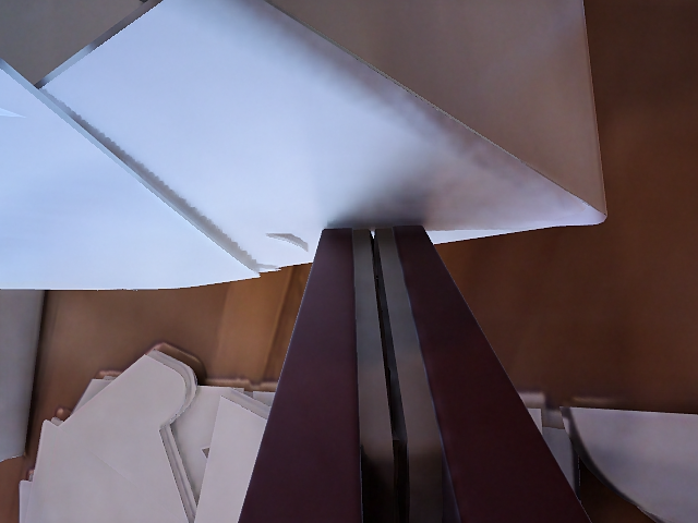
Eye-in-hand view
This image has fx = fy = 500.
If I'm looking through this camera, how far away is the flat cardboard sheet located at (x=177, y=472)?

About 23.5 cm

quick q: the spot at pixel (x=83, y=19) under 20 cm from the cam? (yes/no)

Yes

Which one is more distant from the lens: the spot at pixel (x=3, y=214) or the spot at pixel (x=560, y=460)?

The spot at pixel (x=560, y=460)

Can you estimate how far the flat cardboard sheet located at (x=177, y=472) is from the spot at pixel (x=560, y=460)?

About 17.2 cm

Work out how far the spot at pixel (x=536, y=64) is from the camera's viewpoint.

About 4.7 cm

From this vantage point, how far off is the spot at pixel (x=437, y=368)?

About 3.5 cm

